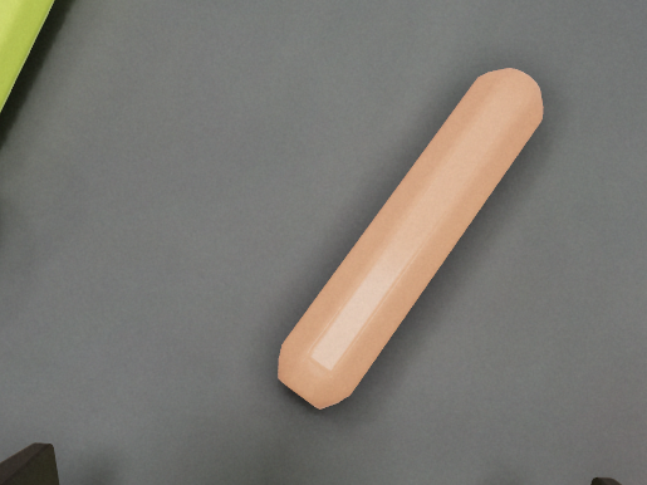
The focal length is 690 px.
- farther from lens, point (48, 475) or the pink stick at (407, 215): the pink stick at (407, 215)
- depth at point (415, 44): 17.5cm
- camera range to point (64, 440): 15.2cm
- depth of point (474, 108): 15.3cm
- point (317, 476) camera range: 15.2cm
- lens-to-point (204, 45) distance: 17.4cm
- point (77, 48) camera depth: 17.3cm
